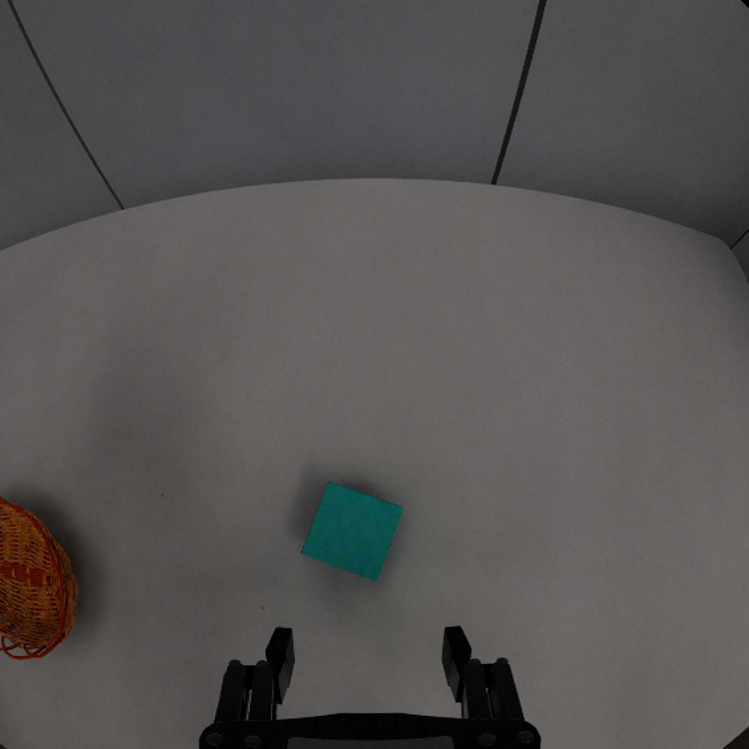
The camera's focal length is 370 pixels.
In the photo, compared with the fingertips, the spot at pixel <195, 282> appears higher.
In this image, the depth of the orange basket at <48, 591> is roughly 18 cm.
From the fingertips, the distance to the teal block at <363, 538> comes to 6 cm.
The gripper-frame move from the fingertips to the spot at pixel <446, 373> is 5 cm to the right, 12 cm up and 11 cm forward.
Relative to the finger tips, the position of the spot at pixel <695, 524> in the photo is higher.
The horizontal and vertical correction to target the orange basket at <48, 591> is 24 cm to the left and 4 cm down.
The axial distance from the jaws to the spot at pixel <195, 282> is 14 cm.
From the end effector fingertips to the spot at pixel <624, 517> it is 20 cm.
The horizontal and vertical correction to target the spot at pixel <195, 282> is 14 cm to the left and 20 cm up.
